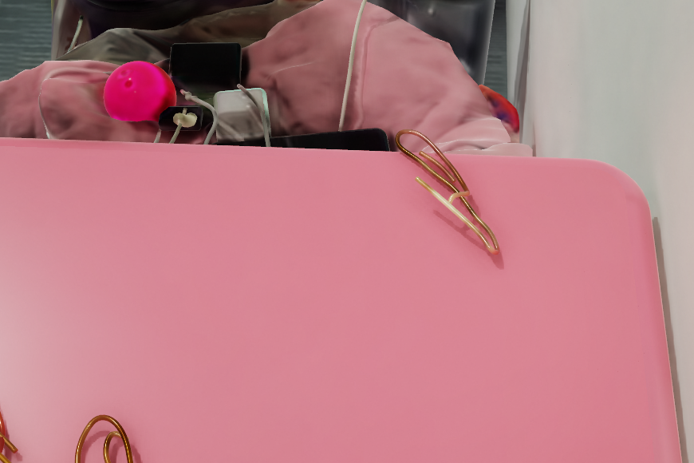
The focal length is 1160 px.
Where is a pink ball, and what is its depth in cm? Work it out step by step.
Pixel: (155, 94)
Edge pixels: (103, 90), (176, 92)
Apparent span = √((176 − 103)² + (92 − 90)²) = 73 px
Actual span ≈ 5.4 cm
Distance = focal length × actual span ÷ apparent span = 1160 × 5.4 ÷ 73 = 85.8 cm
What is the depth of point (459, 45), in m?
1.073
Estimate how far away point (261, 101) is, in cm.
88.1
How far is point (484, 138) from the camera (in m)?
0.843
